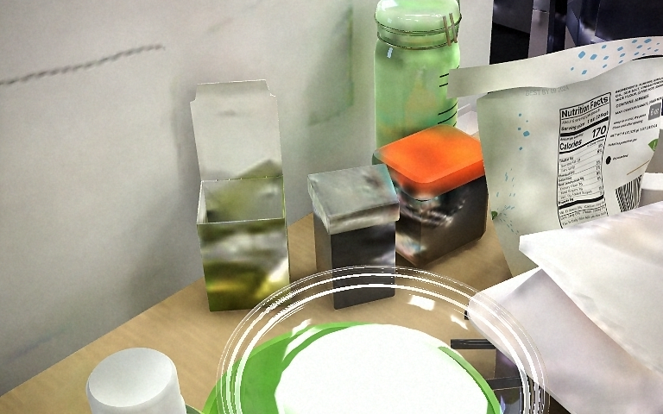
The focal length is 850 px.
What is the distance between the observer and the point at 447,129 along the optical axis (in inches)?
27.16

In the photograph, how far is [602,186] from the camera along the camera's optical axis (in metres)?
0.625

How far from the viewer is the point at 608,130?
616 mm

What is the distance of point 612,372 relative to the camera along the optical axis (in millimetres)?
458

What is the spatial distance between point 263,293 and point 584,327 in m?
0.254

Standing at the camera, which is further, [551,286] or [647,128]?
[647,128]

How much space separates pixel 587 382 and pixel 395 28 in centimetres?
31.7

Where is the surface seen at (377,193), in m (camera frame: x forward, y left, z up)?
(0.612, -0.033, 0.010)

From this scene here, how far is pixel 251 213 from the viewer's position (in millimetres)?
665

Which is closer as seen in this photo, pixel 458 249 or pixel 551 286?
pixel 551 286

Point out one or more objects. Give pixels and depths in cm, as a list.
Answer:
- box (369, 191): 61.4 cm
- green bowl (475, 373): 46.6 cm

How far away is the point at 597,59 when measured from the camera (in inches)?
22.85

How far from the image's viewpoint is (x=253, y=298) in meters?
0.641

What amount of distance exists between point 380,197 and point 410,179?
1.47 inches

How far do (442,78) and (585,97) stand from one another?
128 mm

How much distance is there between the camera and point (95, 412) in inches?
11.37

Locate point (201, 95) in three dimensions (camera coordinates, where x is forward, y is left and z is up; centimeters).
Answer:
(61.1, 9.3, 8.0)

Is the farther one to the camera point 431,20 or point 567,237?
point 431,20
